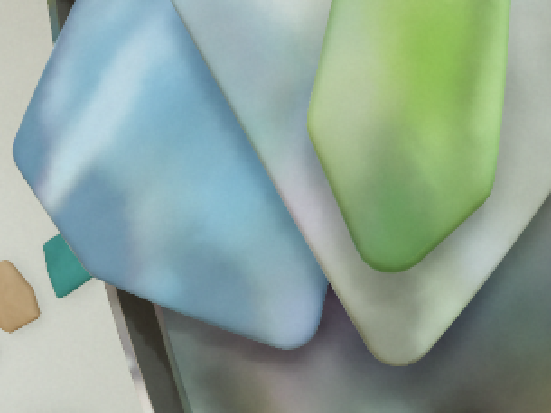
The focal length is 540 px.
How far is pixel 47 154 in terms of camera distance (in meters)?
0.159

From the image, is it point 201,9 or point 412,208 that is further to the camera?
point 201,9

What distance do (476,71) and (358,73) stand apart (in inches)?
1.10

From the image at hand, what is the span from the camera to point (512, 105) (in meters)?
0.126

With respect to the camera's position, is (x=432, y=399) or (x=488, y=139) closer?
(x=488, y=139)

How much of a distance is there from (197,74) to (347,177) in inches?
2.28

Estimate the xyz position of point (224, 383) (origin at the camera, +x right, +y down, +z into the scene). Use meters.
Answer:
(-0.015, 0.053, 0.154)

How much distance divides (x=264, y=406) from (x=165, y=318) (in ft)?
0.131

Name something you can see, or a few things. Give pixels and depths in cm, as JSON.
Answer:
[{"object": "green elongated slab", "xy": [387, 175], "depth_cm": 11.8}, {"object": "tan flat polygon", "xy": [8, 294], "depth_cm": 60.2}]

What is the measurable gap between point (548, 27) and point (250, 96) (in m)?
0.083

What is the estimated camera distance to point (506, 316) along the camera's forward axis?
5.43 inches

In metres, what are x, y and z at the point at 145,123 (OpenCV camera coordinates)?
(-0.038, -0.024, 0.152)

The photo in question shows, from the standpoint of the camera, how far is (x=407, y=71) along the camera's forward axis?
119 mm

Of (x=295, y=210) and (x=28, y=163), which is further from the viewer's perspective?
(x=28, y=163)

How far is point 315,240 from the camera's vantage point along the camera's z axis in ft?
0.431

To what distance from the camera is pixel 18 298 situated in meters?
0.601

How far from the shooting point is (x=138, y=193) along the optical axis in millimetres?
151

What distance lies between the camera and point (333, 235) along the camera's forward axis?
0.131 metres
